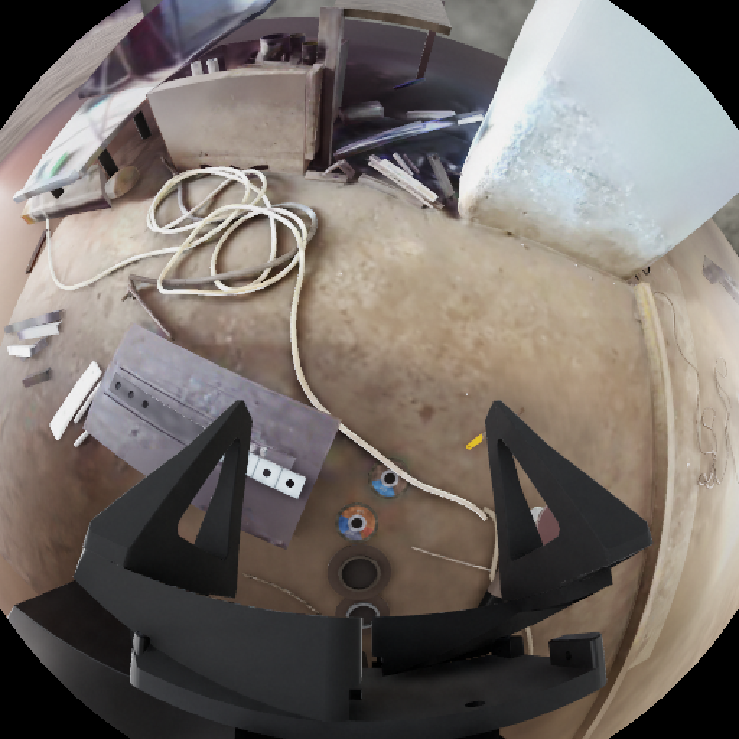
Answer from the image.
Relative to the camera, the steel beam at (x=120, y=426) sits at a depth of 345 mm.
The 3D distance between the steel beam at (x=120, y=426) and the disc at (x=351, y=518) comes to 397 mm.
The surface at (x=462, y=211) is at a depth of 640 mm.
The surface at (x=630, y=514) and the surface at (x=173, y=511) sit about 119 mm from each other.
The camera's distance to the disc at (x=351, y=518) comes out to 454 mm.
